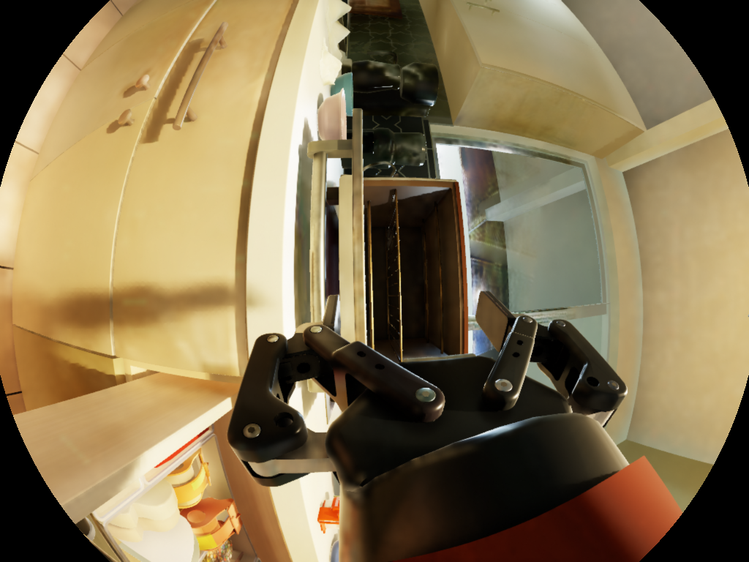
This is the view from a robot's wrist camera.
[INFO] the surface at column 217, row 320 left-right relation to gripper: left
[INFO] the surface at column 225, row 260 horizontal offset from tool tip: 16.5 cm left
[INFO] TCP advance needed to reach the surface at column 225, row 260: 7.7 cm
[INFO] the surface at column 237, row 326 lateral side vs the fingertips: left
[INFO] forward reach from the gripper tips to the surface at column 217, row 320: 5.1 cm
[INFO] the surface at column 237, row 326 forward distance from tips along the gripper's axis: 4.9 cm
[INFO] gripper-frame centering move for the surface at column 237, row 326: 15.1 cm left, then 5.2 cm down
